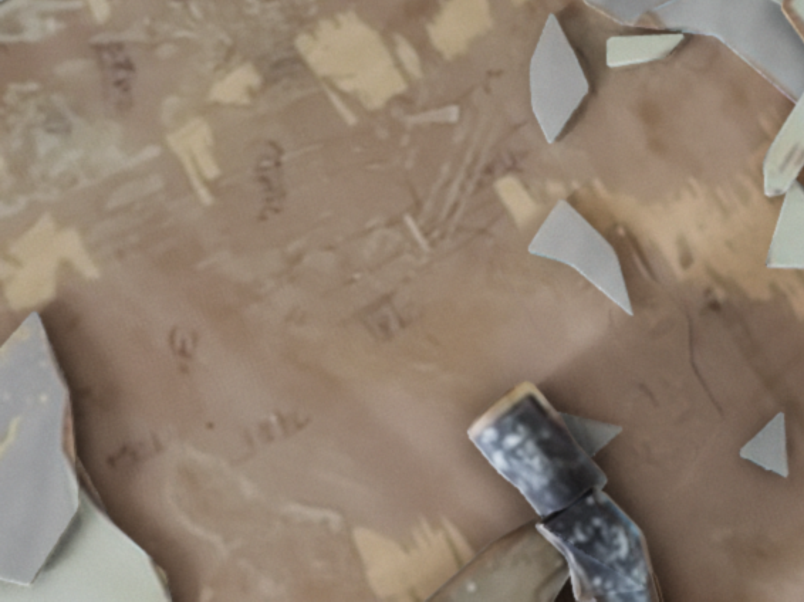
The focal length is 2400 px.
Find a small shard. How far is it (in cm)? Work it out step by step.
Position in the image: (661, 43)
Edge pixels: (606, 51), (675, 48)
Size in pixels = √((675 - 606)² + (51 - 48)²) = 69 px
Actual size ≈ 2.1 cm
Depth = focal length × actual size / size in pixels = 2400 × 2.1 / 69 = 73.0 cm
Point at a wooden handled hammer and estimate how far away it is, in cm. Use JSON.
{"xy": [534, 555], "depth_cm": 67.5}
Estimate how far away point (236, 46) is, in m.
0.747
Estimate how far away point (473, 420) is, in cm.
70.8
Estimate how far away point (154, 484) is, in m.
0.712
